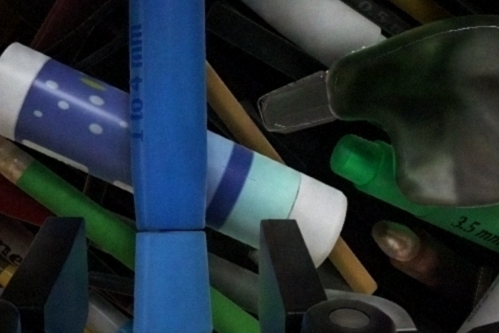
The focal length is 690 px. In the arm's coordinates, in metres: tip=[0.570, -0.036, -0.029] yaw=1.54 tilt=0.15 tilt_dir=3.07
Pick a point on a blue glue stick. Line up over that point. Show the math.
Blue glue stick: at (92, 145)
Spot straight below the gripper: (174, 246)
Offset right in the picture ≈ -0.021 m
Offset up in the picture ≈ 0.020 m
Picture right, in the arm's axes = (cos(yaw), sin(yaw)) = (cos(1.54), sin(1.54)) = (0.031, 1.000)
Picture up, in the arm's axes = (-sin(yaw), cos(yaw)) = (-1.000, 0.031)
Move = offset right × picture right + offset up × picture up = -0.021 × (0.031, 1.000) + 0.020 × (-1.000, 0.031) = (-0.021, -0.020) m
Goal = tip + move = (0.570, -0.036) + (-0.021, -0.020) = (0.549, -0.056) m
Length of the move = √((-0.021)² + (-0.020)²) = 0.029 m
Lined up already (within 0.02 m)? 0.029 ≥ 0.02, so no
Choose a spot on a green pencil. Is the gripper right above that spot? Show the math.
Green pencil: at (2, 150)
Spot straight below the gripper: (174, 246)
Offset right in the picture ≈ -0.046 m
Offset up in the picture ≈ 0.018 m
Picture right, in the arm's axes = (cos(yaw), sin(yaw)) = (cos(1.54), sin(1.54)) = (0.031, 1.000)
Picture up, in the arm's axes = (-sin(yaw), cos(yaw)) = (-1.000, 0.031)
Move = offset right × picture right + offset up × picture up = -0.046 × (0.031, 1.000) + 0.018 × (-1.000, 0.031) = (-0.019, -0.045) m
Goal = tip + move = (0.570, -0.036) + (-0.019, -0.045) = (0.551, -0.081) m
Length of the move = √((-0.019)² + (-0.045)²) = 0.049 m
Lined up (within 0.02 m)? 0.049 ≥ 0.02, so no
